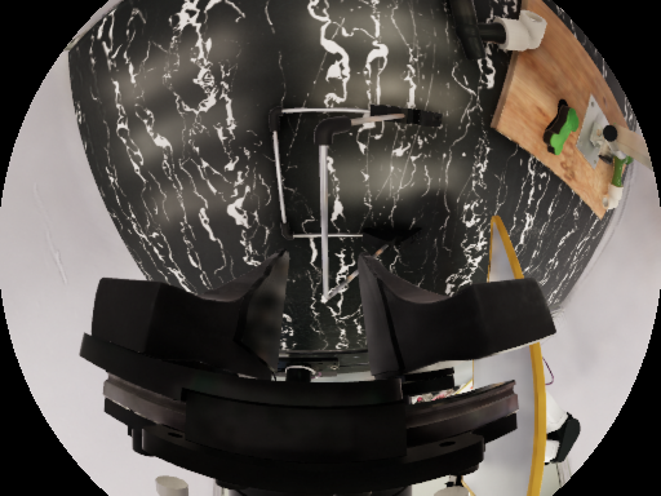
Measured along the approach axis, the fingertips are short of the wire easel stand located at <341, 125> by 0.042 meters.
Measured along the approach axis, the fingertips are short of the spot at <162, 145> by 0.142 meters.
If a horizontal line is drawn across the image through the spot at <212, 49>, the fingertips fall below it.
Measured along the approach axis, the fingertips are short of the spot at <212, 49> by 0.171 meters.
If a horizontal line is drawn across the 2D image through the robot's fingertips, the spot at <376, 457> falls below it.
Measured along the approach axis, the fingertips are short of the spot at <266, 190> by 0.121 meters.
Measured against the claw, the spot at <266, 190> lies left.
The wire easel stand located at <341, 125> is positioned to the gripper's right.
